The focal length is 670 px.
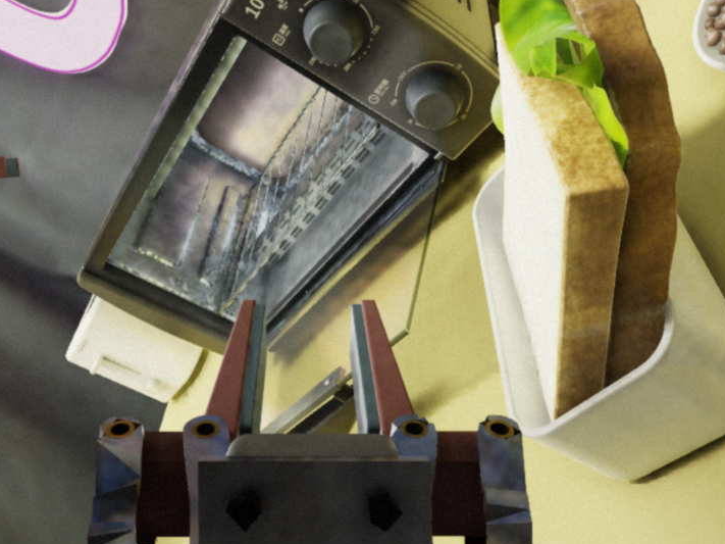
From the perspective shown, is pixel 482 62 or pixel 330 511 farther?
pixel 482 62

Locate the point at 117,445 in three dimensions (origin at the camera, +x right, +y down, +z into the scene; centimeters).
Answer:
(-5.1, 3.6, 13.5)

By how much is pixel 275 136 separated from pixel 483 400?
45.8 centimetres

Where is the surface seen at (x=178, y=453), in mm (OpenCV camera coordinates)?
(-39, 39, 141)

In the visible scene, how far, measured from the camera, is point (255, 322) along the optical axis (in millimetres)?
194

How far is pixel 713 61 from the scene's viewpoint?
0.305 meters

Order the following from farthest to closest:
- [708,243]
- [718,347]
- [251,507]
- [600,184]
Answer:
[708,243] → [718,347] → [600,184] → [251,507]

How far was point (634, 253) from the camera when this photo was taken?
211 mm

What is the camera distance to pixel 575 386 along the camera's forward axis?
9.39 inches

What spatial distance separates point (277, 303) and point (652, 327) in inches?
17.56

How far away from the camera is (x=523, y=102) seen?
22.2 cm

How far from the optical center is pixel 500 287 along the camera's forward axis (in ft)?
1.036

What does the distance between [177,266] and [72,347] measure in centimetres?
33.6

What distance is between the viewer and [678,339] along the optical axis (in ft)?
0.710

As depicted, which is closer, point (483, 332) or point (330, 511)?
point (330, 511)

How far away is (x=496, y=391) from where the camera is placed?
0.355 metres

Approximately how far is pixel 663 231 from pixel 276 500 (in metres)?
0.167

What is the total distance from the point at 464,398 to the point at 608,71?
0.219 m

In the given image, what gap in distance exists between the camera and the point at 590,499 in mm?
275

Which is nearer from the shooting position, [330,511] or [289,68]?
[330,511]

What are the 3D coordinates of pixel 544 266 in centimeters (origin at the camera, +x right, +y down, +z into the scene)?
(6.1, -0.2, 23.2)

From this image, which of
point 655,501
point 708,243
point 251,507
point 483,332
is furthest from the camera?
point 483,332

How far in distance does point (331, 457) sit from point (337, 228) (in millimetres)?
519
